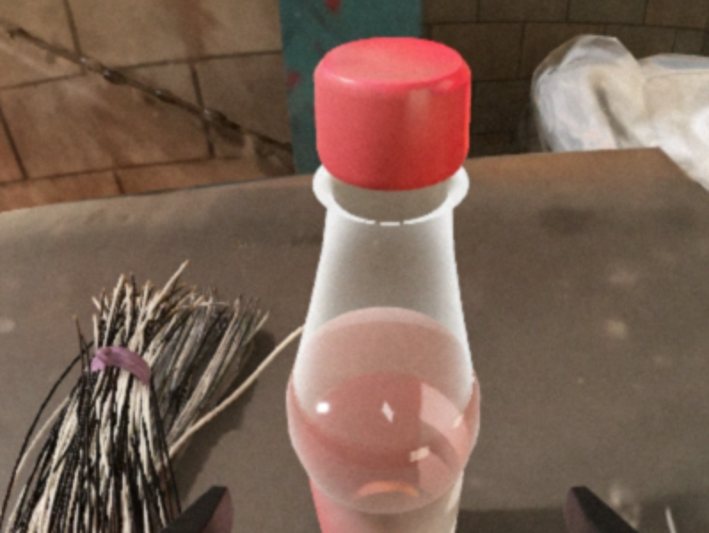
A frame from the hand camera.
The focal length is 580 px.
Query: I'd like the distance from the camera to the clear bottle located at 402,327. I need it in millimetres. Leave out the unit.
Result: 113
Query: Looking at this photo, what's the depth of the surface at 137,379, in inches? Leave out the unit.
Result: 10.9
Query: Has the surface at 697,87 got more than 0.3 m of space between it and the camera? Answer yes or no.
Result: yes
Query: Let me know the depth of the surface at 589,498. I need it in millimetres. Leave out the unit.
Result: 124
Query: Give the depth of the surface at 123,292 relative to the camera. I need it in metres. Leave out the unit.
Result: 0.312
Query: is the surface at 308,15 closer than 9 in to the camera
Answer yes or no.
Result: no
